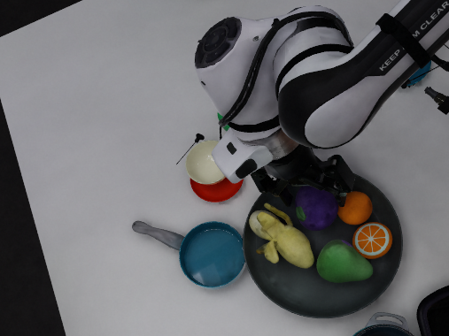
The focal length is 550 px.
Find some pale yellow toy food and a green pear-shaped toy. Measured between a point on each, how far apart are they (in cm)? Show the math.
Pale yellow toy food: pixel (274, 232), depth ≈ 85.8 cm
Green pear-shaped toy: pixel (334, 263), depth ≈ 82.4 cm
Difference in the image plane ≈ 9.9 cm
Depth difference = 85.8 - 82.4 = 3.4 cm
Straight-line distance = √(difference in the image plane² + depth difference²) = √(9.9² + 3.4²) = 10.5 cm
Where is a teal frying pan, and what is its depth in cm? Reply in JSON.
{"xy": [210, 249], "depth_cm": 93.0}
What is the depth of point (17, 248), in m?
1.857
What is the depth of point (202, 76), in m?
0.627
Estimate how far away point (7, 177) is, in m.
1.942
